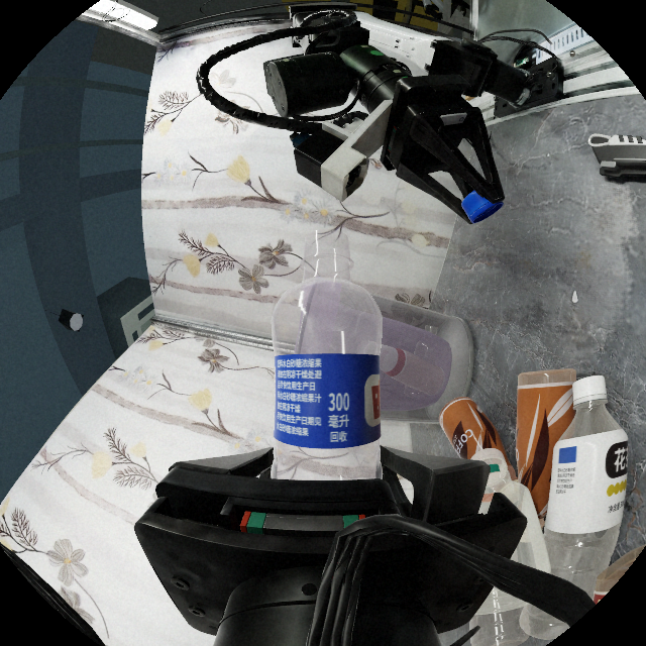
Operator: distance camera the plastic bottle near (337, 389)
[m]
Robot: Approximately 0.11 meters.
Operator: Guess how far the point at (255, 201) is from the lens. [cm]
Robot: 68 centimeters, roughly.
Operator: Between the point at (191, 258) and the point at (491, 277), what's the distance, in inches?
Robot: Roughly 32 inches in a straight line.
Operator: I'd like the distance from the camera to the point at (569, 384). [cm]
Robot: Maybe 15 centimeters.
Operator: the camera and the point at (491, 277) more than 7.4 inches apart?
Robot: yep
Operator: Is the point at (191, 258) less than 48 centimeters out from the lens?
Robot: nope
